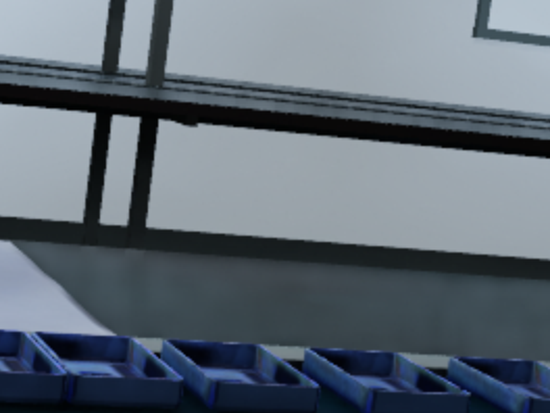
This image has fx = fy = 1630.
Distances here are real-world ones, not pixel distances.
Between the spot at pixel <148, 316> and the spot at pixel <540, 290>, what's the distance?
53 cm
What's the depth of the spot at pixel <540, 290> in this frame?
165 cm
Please determine whether the spot at pixel <169, 389> is closer to the camera than the spot at pixel <148, 316>.
Yes
Guess how far the spot at pixel <169, 278> is from the lens.
143 cm
Which sits in front relative to the camera, the spot at pixel <119, 276> or the spot at pixel <223, 368>?
The spot at pixel <223, 368>
For this image, determine the depth of the spot at pixel <542, 341>.
137 cm
Length of the straight line joining the spot at pixel <223, 368> and the spot at pixel <169, 278>?
32 cm
